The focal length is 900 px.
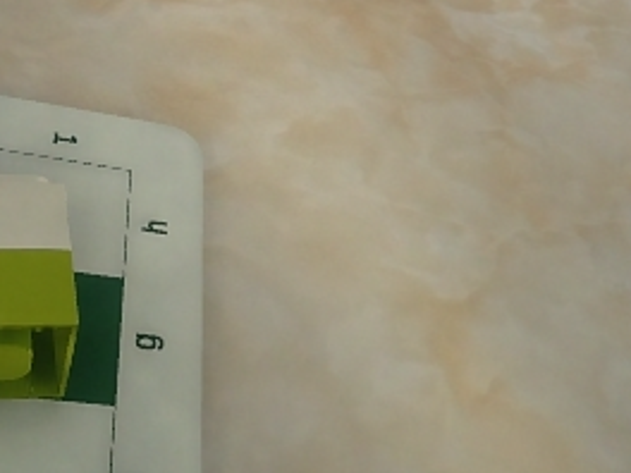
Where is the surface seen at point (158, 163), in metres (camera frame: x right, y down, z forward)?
(-0.045, -0.021, 0.258)

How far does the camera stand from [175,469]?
202 mm

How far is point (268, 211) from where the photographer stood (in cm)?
26.4

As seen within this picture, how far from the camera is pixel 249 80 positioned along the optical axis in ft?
0.974

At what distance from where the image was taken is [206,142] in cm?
27.4

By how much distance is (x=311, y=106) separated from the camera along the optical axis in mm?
299

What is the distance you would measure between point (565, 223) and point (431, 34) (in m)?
0.090

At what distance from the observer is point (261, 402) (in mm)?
224

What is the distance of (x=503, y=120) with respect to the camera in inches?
12.81

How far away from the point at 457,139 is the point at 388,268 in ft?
0.220

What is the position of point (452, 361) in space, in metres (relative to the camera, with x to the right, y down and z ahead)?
(0.037, 0.035, 0.252)

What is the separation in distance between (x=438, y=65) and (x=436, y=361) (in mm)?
127

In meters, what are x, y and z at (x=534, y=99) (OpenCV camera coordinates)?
(0.078, -0.049, 0.339)

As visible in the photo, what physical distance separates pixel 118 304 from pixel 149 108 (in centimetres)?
7.5

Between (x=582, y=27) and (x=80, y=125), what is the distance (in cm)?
21.7

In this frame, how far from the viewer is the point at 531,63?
352mm

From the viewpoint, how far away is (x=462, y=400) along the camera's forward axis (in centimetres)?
24.5
